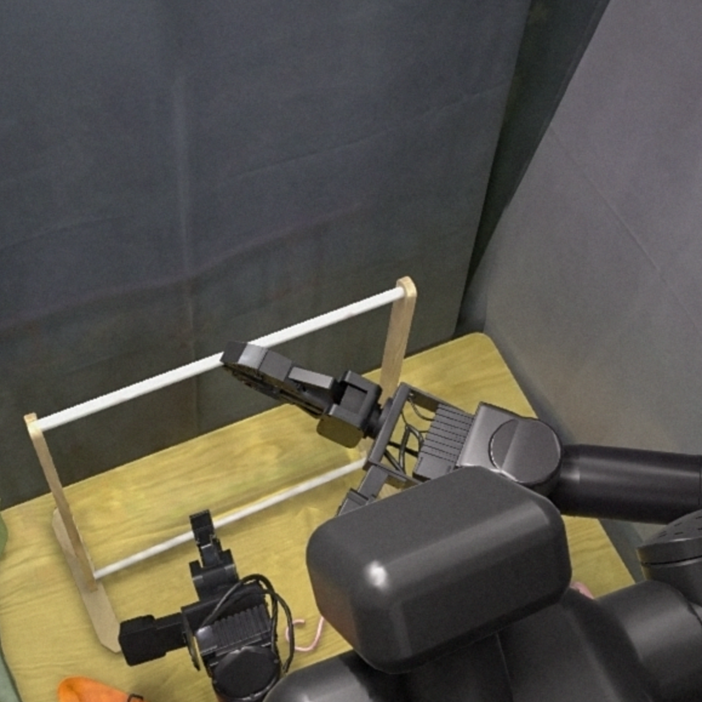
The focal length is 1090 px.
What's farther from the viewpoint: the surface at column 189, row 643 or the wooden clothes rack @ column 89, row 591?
The wooden clothes rack @ column 89, row 591.
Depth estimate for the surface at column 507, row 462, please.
108.3cm.
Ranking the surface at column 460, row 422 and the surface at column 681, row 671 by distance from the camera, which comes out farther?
The surface at column 460, row 422.
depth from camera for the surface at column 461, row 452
110.1cm.
